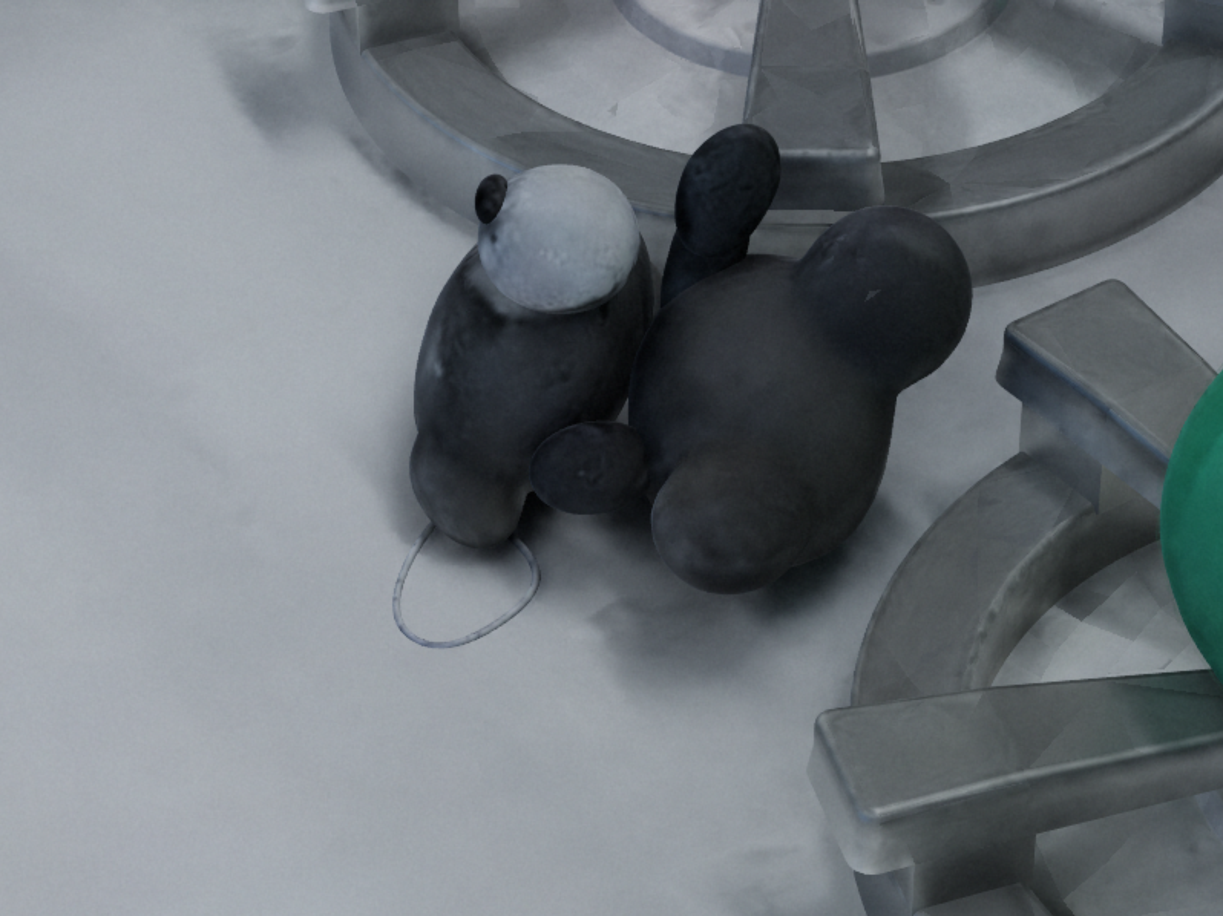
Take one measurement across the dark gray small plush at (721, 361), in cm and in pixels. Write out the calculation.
Real span ≈ 6.7 cm
Opposite edges: (415, 419), (969, 316)
Span in the image = √((969 − 415)² + (419 − 316)²) = 563 px
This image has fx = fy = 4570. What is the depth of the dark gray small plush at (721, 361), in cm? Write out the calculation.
Distance = focal length × real span ÷ span in the image = 4570 × 6.7 ÷ 563 = 54.4 cm
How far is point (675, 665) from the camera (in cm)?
52.5
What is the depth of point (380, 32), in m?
0.598
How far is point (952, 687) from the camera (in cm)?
50.4
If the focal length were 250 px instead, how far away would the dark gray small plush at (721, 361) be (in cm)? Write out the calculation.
Distance = focal length × real span ÷ span in the image = 250 × 6.7 ÷ 563 = 3.0 cm
